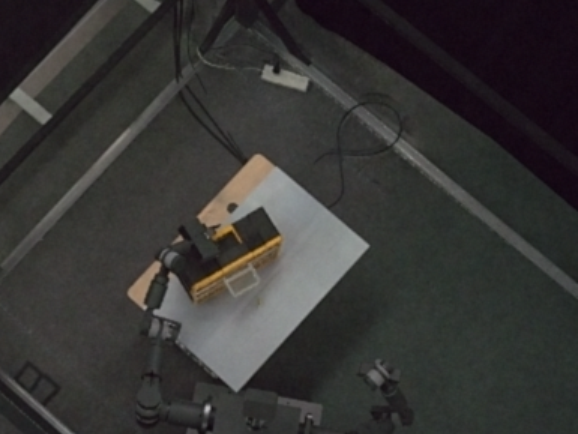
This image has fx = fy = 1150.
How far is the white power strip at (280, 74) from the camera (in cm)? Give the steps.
Physical span ≈ 21.7 cm
Endpoints: (264, 69), (307, 83)
Apparent span = √((307 - 264)² + (83 - 69)²) = 45 px
Distance = focal length · physical span / apparent span = 1150 · 21.7 / 45 = 554.6 cm
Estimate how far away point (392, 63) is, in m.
5.390
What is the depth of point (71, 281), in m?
5.292
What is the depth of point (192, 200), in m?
5.359
